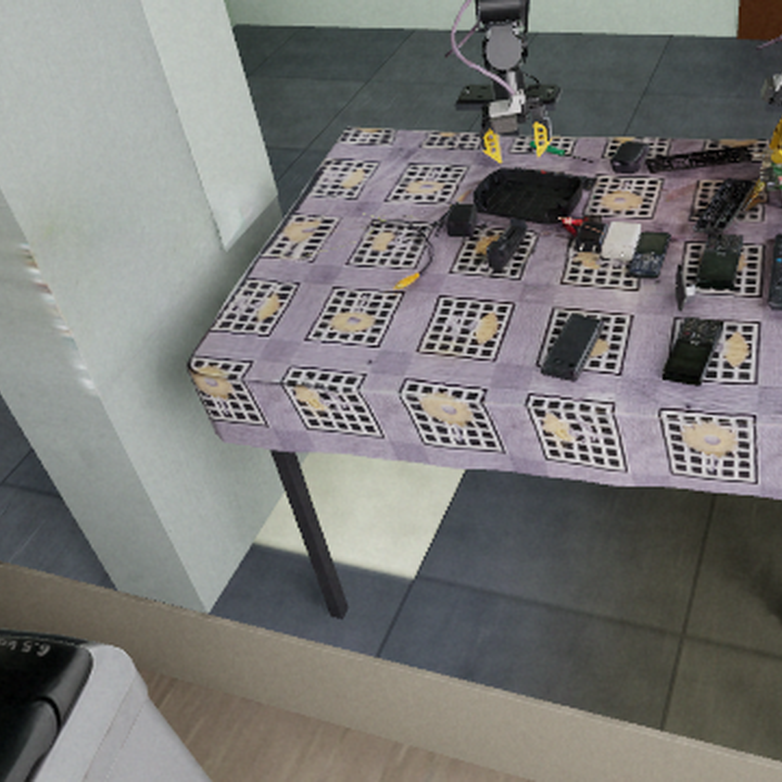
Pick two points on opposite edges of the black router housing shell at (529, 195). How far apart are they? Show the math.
Real size ≈ 19.4 cm
Edge pixels: (475, 188), (579, 203)
Size in the image = √((579 − 475)² + (203 − 188)²) = 105 px
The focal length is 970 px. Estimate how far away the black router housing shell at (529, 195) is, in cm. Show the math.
Distance from the camera = focal length × real size ÷ size in the image = 970 × 19.4 ÷ 105 = 179.2 cm
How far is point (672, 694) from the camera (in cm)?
177.2
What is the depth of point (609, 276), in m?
1.542
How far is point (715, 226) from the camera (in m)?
1.578
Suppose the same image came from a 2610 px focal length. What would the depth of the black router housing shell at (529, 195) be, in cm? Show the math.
Distance from the camera = focal length × real size ÷ size in the image = 2610 × 19.4 ÷ 105 = 482.2 cm
